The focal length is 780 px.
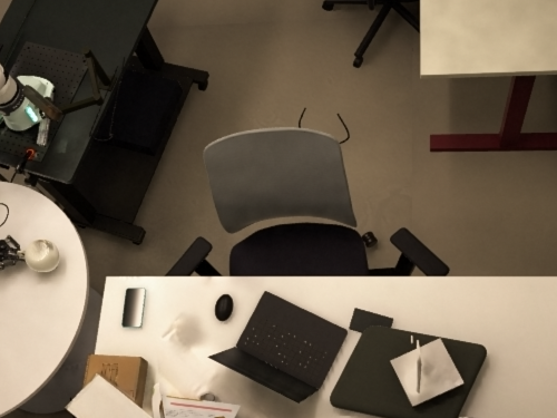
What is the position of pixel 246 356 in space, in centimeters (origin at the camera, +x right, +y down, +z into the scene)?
(-10.0, 46.3, 245.3)

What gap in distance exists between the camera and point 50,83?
2843mm

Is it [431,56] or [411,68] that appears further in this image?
[411,68]

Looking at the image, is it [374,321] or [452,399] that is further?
[374,321]

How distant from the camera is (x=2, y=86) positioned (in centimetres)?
249.7

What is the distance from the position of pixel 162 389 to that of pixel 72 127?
1008 mm

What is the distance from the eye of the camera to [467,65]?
278.4 cm

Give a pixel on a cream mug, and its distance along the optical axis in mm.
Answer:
[47,254], 2632 mm

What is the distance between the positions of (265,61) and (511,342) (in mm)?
1956

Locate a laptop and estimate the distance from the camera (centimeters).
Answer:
(304, 339), 247.8 centimeters

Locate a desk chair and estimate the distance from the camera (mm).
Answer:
[240, 173], 2511 mm

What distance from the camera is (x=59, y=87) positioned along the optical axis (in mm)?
2882

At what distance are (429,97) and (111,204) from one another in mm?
1523

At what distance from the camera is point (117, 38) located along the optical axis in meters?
2.940

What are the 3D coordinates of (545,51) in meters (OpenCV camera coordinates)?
(0.921, -0.543, 2.757)

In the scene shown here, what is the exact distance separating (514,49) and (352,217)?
2.712ft

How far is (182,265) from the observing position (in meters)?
2.708

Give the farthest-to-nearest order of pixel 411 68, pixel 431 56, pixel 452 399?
pixel 411 68, pixel 431 56, pixel 452 399

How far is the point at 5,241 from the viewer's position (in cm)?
271.2

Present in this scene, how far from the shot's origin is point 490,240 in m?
3.293
